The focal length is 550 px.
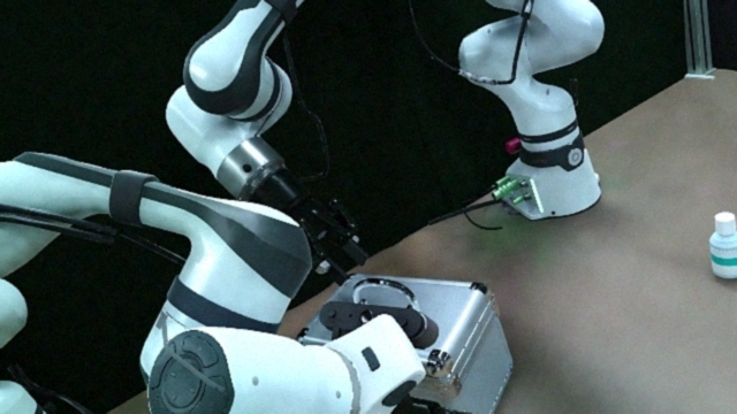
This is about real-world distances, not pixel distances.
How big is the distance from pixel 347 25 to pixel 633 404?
2.645ft

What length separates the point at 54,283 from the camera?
976 mm

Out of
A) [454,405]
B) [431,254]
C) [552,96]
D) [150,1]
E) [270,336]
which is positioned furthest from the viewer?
[431,254]

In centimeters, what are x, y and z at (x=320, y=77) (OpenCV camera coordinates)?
(-9.4, -25.5, 107.2)

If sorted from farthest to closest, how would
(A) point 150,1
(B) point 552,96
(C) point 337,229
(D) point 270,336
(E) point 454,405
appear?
(B) point 552,96, (A) point 150,1, (C) point 337,229, (E) point 454,405, (D) point 270,336

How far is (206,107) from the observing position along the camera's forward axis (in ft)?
2.240

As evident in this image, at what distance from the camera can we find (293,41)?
1037 millimetres

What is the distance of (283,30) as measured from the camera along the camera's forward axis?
0.716m

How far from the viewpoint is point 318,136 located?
109.9 centimetres

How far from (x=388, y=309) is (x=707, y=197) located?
0.765 meters

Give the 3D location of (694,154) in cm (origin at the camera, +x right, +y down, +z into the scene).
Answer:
(66.6, -10.7, 111.3)

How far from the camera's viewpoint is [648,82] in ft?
4.572

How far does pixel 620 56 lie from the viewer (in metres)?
1.328

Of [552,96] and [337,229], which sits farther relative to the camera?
[552,96]

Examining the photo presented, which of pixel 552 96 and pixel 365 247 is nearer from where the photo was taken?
pixel 552 96

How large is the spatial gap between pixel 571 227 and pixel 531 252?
0.100 m

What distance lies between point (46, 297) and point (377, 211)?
0.649m

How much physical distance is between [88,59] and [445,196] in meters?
0.754

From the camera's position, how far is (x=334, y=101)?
3.585ft

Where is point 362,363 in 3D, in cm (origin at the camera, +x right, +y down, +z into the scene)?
(-0.5, 13.1, 45.6)

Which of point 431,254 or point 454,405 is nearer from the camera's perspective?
point 454,405

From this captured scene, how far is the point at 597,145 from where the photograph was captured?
50.93 inches

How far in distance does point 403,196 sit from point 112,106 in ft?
1.975
